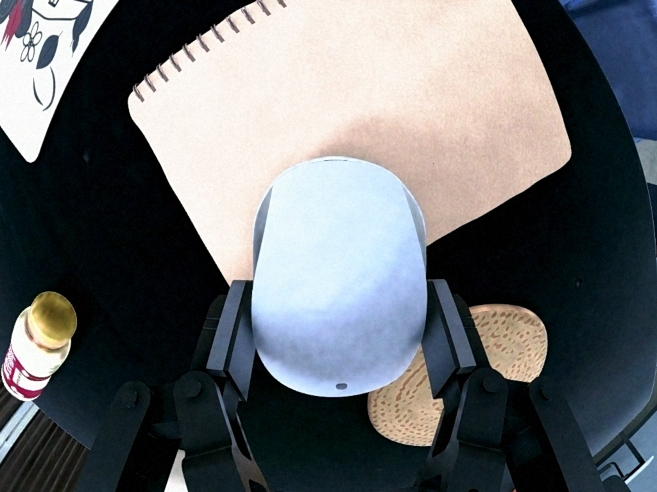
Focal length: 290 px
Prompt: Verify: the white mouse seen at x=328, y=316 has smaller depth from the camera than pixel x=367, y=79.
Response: Yes

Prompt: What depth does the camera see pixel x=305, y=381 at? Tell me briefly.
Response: Somewhere near 10.0 cm.

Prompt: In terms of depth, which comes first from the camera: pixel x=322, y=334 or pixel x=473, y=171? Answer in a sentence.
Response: The nearer one is pixel x=322, y=334.

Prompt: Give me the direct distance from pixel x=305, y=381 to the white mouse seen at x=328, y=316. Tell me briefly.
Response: Somewhere around 4.0 cm.

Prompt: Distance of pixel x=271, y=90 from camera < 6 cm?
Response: No

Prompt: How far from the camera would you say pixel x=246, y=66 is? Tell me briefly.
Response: About 11.7 cm from the camera.

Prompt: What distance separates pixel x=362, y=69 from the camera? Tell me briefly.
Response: 11.9 cm.

